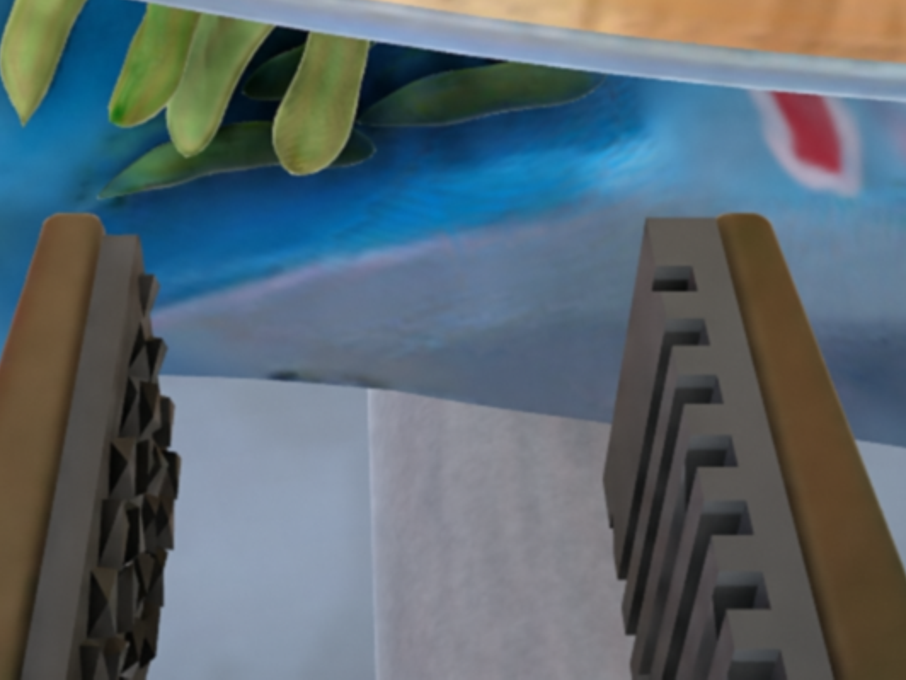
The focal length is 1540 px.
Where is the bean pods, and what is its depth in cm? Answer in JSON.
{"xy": [498, 86], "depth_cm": 28.2}
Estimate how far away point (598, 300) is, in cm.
30.4
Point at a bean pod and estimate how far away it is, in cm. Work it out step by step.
Pixel: (150, 65)
Opposite edges: (126, 56), (183, 77)
Span in pixels = √((183 - 126)² + (77 - 56)²) = 61 px
Actual span ≈ 1.1 cm
Distance from the camera = focal length × actual span / span in pixels = 1540 × 1.1 / 61 = 27.8 cm
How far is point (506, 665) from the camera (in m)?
0.553
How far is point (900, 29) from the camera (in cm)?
15.6
